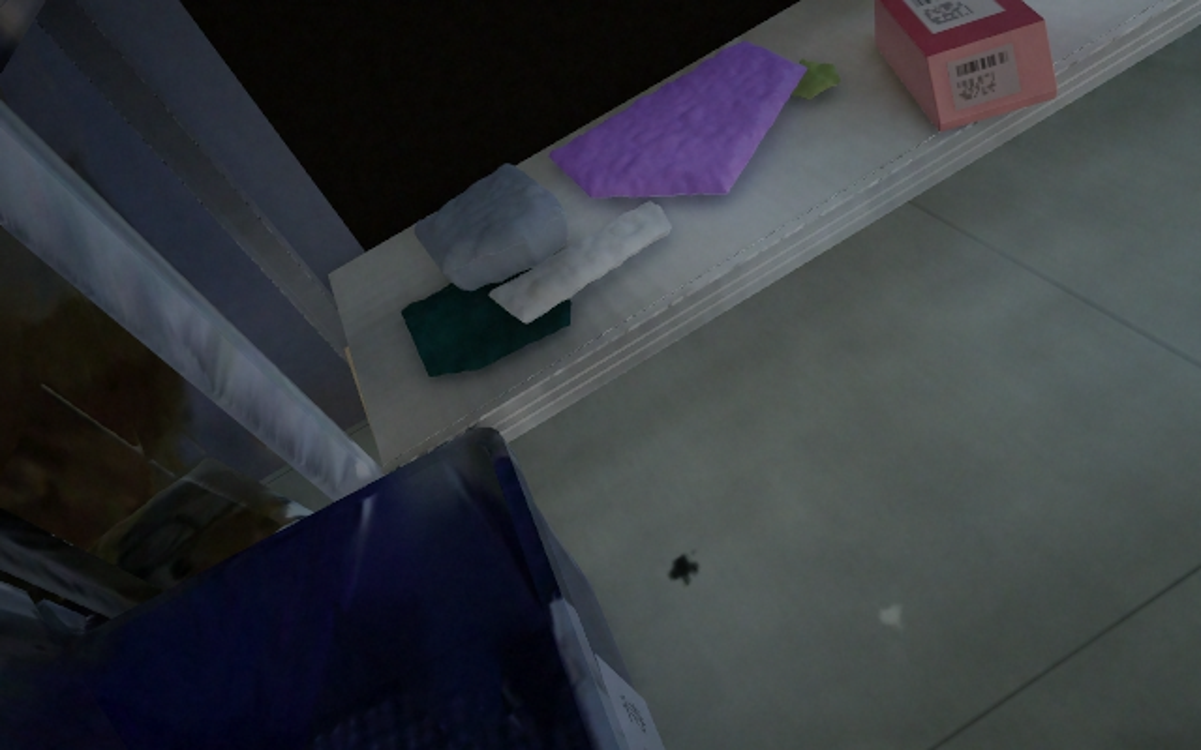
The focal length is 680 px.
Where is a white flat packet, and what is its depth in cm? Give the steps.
Position in the image: (552, 278)
Opposite edges: (505, 309), (665, 215)
Span in pixels = √((665 - 505)² + (309 - 215)²) = 186 px
Physical span ≈ 19.7 cm
Distance = focal length × physical span / span in pixels = 680 × 19.7 / 186 = 72.0 cm
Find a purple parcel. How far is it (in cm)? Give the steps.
Position in the image: (712, 115)
Opposite edges: (595, 198), (806, 71)
Span in pixels = √((806 - 595)² + (198 - 71)²) = 246 px
Physical span ≈ 29.2 cm
Distance = focal length × physical span / span in pixels = 680 × 29.2 / 246 = 80.7 cm
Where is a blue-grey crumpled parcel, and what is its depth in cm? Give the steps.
Position in the image: (526, 233)
Opposite edges: (439, 269), (552, 193)
Span in pixels = √((552 - 439)² + (269 - 193)²) = 136 px
Physical span ≈ 14.4 cm
Distance = focal length × physical span / span in pixels = 680 × 14.4 / 136 = 72.0 cm
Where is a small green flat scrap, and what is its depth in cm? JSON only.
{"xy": [807, 85], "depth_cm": 79.9}
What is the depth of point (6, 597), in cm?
64.4
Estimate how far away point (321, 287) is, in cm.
90.1
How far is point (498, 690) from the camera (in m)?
0.742
